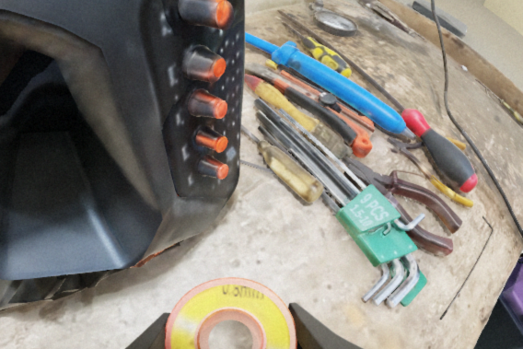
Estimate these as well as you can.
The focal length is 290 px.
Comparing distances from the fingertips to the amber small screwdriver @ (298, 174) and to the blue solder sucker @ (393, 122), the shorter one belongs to the amber small screwdriver.
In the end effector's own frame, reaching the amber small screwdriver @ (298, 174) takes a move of 5.9 cm to the right, 2.2 cm up and 13.8 cm forward.
